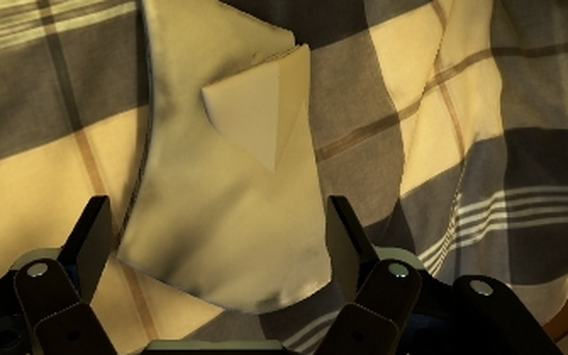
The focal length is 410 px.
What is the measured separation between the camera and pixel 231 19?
0.848 ft

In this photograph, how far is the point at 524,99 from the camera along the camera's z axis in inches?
17.06

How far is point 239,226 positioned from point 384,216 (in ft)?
0.475

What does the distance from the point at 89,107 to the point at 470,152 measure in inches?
13.83

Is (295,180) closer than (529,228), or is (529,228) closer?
(295,180)

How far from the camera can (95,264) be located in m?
0.133

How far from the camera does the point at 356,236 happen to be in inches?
5.27

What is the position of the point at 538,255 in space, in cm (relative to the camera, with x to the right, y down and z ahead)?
(24.5, 7.1, 46.8)

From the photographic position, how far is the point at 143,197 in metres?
0.234

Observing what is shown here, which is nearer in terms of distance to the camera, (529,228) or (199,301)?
(199,301)

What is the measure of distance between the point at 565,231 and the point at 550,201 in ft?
0.109

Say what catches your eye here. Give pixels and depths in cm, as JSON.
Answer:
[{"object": "folded cloth", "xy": [187, 213], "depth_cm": 25.1}]

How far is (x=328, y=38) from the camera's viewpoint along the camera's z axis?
312mm

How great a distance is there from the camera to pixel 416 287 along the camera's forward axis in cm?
11.4

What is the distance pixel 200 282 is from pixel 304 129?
124 millimetres

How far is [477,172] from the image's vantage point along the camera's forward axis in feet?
1.424

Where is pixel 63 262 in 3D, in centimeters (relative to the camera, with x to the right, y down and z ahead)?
(-6.3, 2.4, 11.3)

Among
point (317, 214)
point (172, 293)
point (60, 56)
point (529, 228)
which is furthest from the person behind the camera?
point (529, 228)
